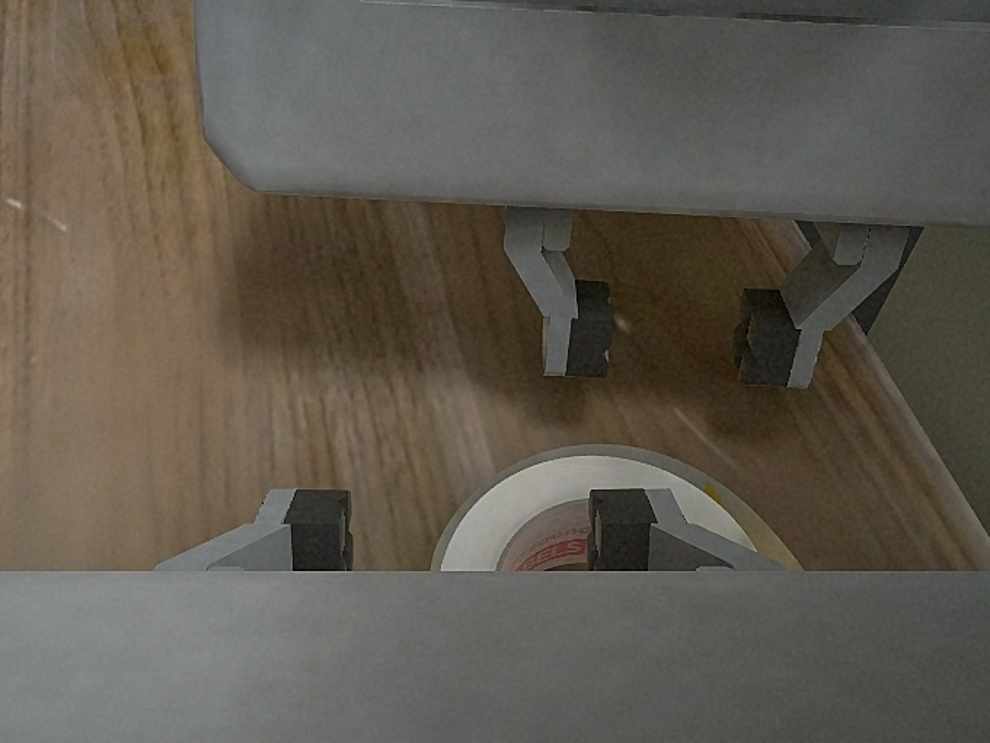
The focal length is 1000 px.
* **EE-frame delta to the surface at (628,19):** right 3 centimetres, up 9 centimetres, forward 1 centimetre
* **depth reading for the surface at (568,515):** 21 centimetres
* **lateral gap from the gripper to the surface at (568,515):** right 2 centimetres
